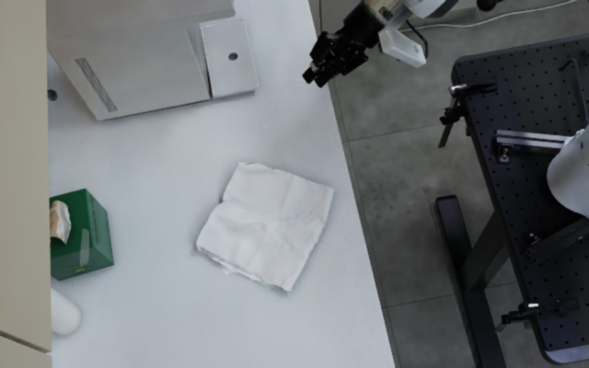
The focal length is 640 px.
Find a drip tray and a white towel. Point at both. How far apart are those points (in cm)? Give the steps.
Drip tray: at (236, 78), depth ≈ 133.3 cm
White towel: at (247, 224), depth ≈ 120.0 cm
Difference in the image plane ≈ 29.4 cm
Depth difference = 133.3 − 120.0 = 13.3 cm
Straight-line distance = √(difference in the image plane² + depth difference²) = √(29.4² + 13.3²) = 32.3 cm
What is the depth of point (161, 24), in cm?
109.4
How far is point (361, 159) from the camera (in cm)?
221.2
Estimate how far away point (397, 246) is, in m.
2.077
